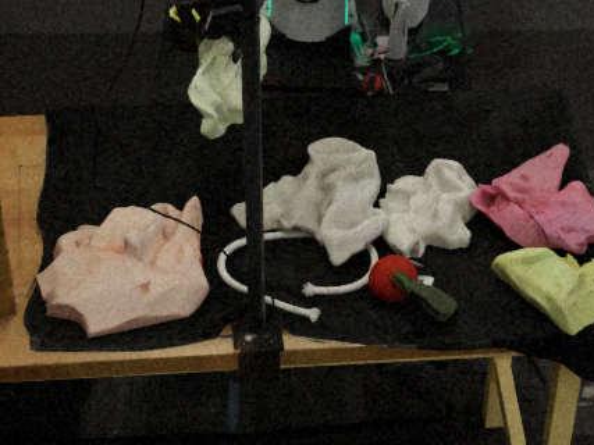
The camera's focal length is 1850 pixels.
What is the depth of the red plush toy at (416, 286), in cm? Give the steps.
Real span ~ 14.7 cm
Opposite edges: (370, 270), (456, 301)
Span in the image = sqrt((456 - 370)**2 + (301 - 270)**2) = 91 px
Depth = focal length * real span / span in the image = 1850 * 14.7 / 91 = 298.8 cm
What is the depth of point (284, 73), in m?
3.502
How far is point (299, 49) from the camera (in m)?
3.554
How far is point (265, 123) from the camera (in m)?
3.296
